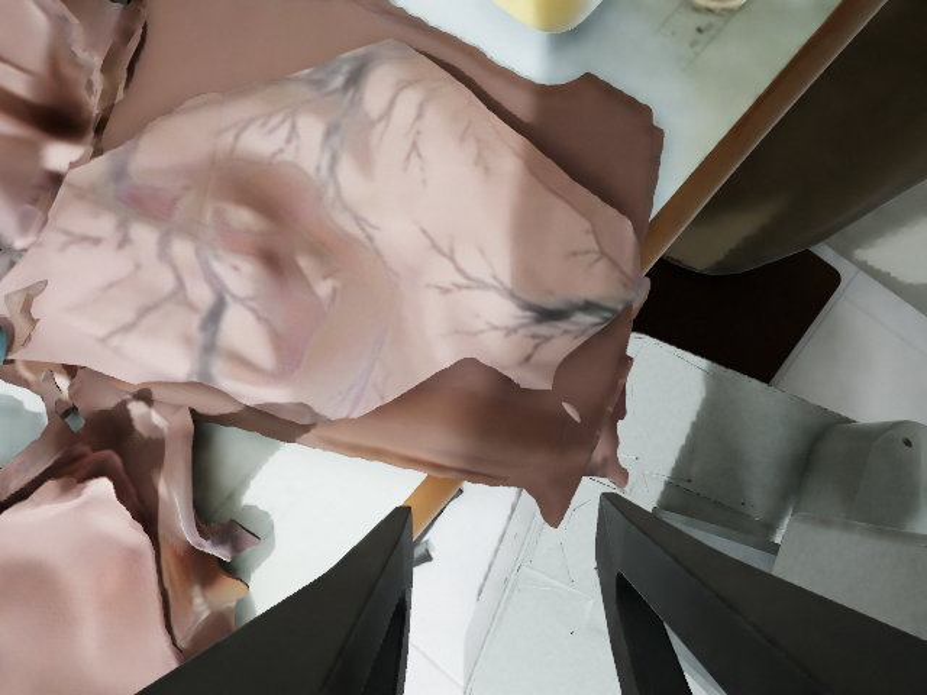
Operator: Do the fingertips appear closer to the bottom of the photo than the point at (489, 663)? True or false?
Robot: False.
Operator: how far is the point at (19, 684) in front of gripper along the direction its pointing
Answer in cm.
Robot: 3.1 centimetres.
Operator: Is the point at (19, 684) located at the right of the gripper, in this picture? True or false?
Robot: False.
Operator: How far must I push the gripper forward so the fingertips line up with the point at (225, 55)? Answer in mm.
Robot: 159 millimetres.
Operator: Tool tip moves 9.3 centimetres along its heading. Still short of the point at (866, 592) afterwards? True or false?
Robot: True.
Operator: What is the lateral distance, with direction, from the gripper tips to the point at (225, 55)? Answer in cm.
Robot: 9.9 centimetres left.
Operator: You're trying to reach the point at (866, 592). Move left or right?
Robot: Right.
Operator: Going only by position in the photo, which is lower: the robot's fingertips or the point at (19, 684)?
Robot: The point at (19, 684).
